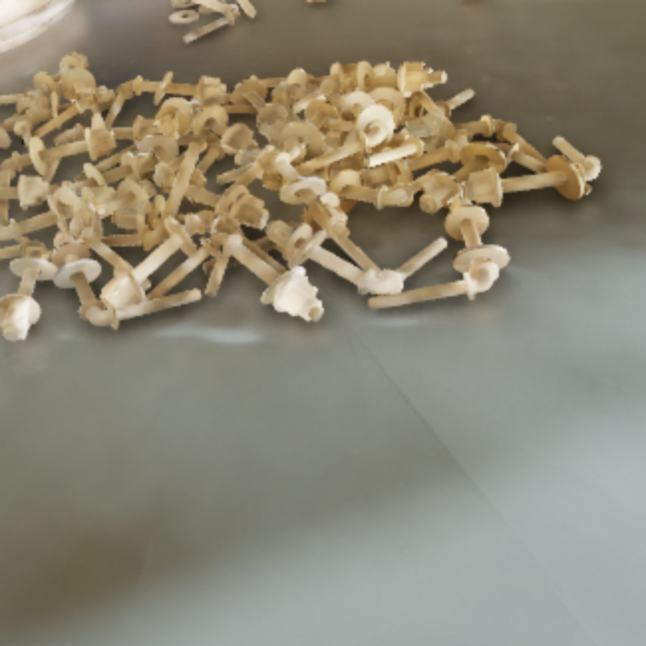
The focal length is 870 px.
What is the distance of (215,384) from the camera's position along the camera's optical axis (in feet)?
1.454

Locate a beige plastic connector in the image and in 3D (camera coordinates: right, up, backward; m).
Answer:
(38, 191), at (-0.190, 0.088, -0.560)

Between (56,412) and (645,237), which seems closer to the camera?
(56,412)

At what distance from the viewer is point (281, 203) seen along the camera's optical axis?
1.848 ft

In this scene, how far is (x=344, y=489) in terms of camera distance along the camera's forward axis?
395 millimetres

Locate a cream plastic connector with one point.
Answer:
[120,297]

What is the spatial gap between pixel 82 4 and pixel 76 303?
0.499 meters

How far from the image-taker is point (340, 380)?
444 mm

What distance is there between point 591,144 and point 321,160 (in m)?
0.183

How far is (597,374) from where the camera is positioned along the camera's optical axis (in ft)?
1.461

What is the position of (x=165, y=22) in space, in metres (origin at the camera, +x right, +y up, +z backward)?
(-0.150, 0.290, -0.806)

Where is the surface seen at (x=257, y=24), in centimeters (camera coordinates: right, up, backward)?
(-6.0, 27.6, -78.8)

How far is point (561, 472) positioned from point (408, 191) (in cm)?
19.7

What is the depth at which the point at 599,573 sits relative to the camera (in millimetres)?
367

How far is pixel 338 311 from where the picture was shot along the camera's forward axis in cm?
48.3

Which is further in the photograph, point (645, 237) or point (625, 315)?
point (645, 237)

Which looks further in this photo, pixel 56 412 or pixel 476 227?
pixel 476 227

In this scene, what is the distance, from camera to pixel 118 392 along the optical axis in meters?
0.440

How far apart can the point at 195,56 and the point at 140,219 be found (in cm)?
28.2
